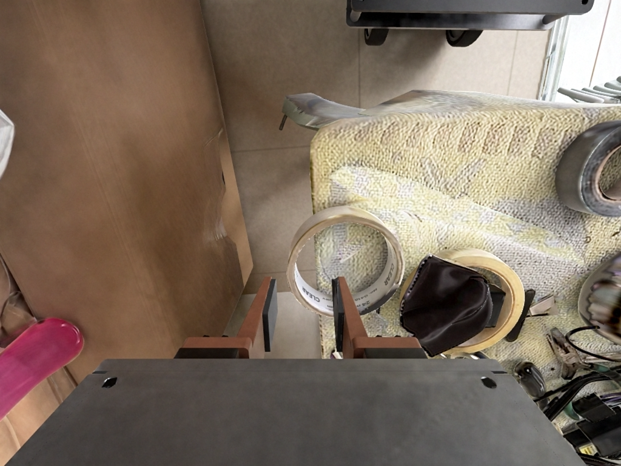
### In this picture, how far from the camera is the grey tape roll @ (600,145)? [centimetres] Just the number.
18.9

### Between the pink water bottle @ (36,354) and the surface at (360,148), which is nearer the lens?
surface at (360,148)

### depth from camera for the surface at (142,280)
[centimetres] Just the number.
43.0

### Depth reading at the black cloth @ (431,303)? [centimetres] Just the number.
22.8

### Tell me which of the small flat scrap @ (544,309) and the surface at (402,130) sits nearer to the lens.
surface at (402,130)

### is the clear tape roll @ (315,301) more distant from the lens than the surface at (282,210)
(Y/N)
N.

### Please give distance of the small flat scrap @ (544,309) from the black cloth @ (431,303). [centimetres] Just the number.
12.7

